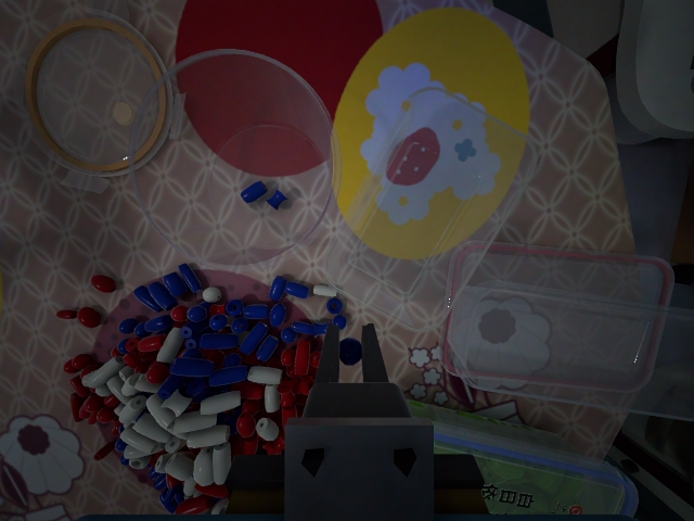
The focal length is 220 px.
<question>Work out how far the gripper fingertips are from the clear empty rectangular box at (565,329). Measure in centimetres. Tell me briefly.</question>
<answer>I estimate 23.1 cm.</answer>
<question>Tell me if the clear tub at (425,218) is further right than the fingers.</question>
<answer>yes</answer>
<question>Need the left-right offset of the clear round tub at (223,102) wrt the fingertips. Measure in centimetres. Tell me briefly.</question>
<answer>That's 10.8 cm to the left.</answer>
<question>Along the direction of approach, how far does the clear round tub at (223,102) lie ahead of the tips? Measure in centimetres. Tell me briefly.</question>
<answer>Estimated 12.3 cm.</answer>
